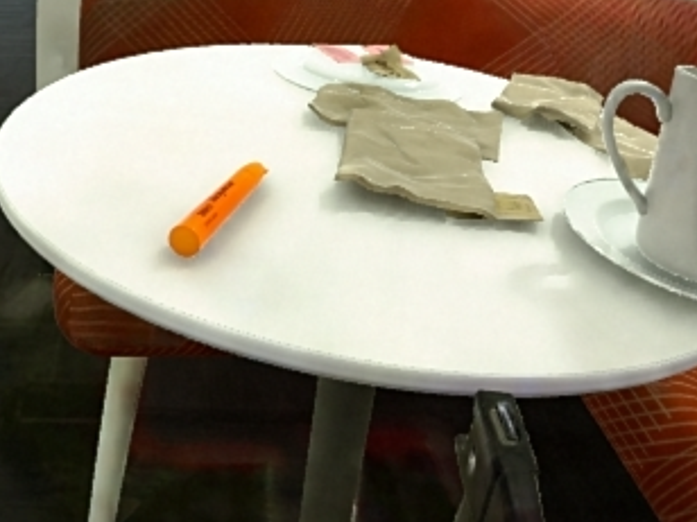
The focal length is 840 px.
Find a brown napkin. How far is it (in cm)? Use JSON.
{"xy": [431, 166], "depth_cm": 60.7}
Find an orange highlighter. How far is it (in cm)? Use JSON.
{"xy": [231, 188], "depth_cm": 49.0}
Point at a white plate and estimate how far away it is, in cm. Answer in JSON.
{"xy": [306, 75], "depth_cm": 76.0}
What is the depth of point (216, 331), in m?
0.40
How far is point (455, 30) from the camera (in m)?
1.43
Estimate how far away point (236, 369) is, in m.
1.63
